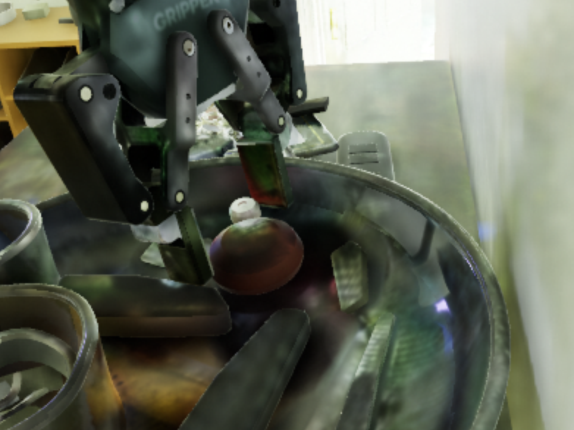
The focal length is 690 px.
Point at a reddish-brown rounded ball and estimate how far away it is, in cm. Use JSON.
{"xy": [262, 264], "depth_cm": 31.2}
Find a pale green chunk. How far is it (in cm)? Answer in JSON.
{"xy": [351, 263], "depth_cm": 32.1}
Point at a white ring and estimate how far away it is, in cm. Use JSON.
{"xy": [6, 13], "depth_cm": 195.8}
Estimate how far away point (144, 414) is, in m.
0.278
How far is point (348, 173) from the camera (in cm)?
34.3
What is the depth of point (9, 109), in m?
1.914
